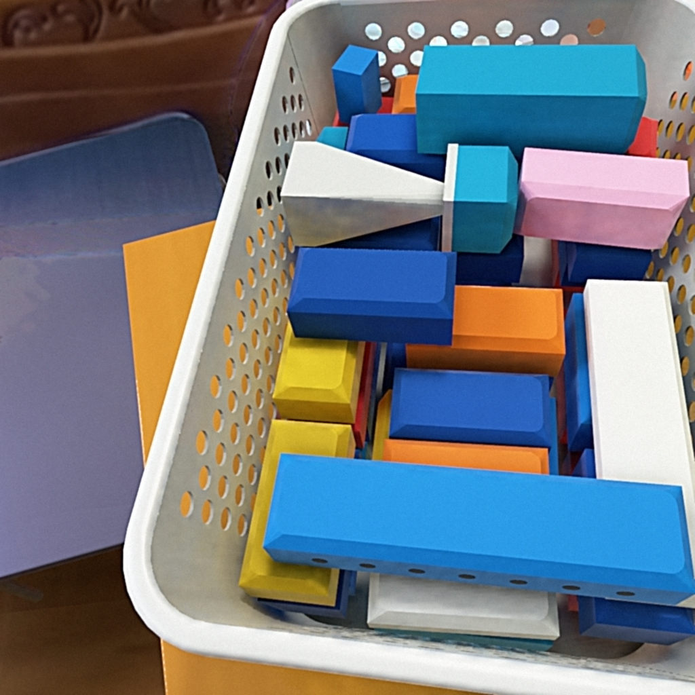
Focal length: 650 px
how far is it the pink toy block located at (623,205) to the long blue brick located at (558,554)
Approx. 5.6 inches.
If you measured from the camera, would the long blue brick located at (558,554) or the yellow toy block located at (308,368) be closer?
The long blue brick.
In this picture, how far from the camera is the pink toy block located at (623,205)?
Approx. 10.2 inches.
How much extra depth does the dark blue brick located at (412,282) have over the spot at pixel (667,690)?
Approx. 3.6 inches.
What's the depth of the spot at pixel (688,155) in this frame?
Approx. 11.3 inches.
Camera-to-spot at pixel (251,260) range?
Approx. 10.7 inches.
